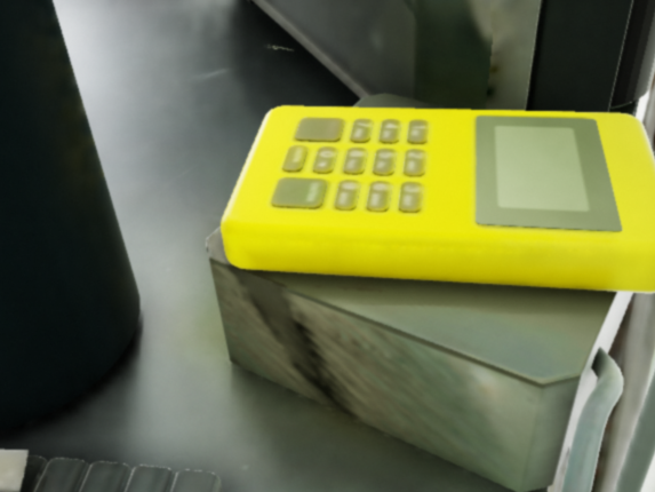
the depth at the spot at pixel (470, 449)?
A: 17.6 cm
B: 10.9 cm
A
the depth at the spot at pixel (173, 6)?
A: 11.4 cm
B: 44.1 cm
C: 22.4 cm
B
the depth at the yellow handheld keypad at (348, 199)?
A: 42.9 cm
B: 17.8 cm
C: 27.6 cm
B
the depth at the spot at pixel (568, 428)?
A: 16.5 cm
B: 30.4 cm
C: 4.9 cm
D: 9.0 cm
A
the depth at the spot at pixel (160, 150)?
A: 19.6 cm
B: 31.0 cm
B
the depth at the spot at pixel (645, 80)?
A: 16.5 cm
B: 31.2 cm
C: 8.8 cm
B
